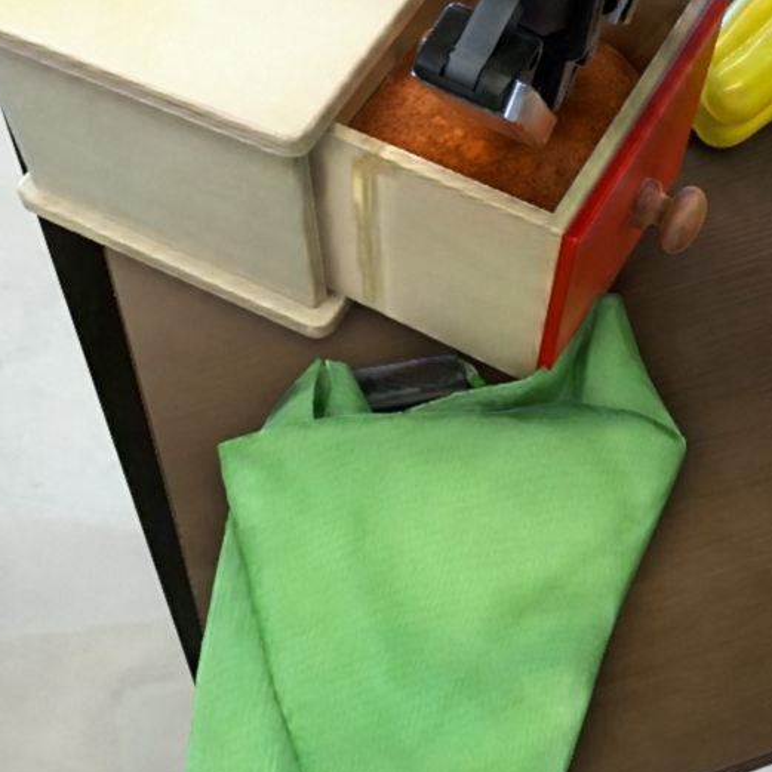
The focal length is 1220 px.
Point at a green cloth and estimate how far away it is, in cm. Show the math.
Location: (448, 658)
Edges: (213, 590), (580, 726)
Size in pixels = sqrt((580 - 213)^2 + (726 - 590)^2) = 391 px
Actual size ≈ 11.8 cm
Depth = focal length * actual size / size in pixels = 1220 * 11.8 / 391 = 36.8 cm
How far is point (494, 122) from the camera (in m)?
0.343
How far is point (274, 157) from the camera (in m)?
0.384
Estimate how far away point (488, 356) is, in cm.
42.5
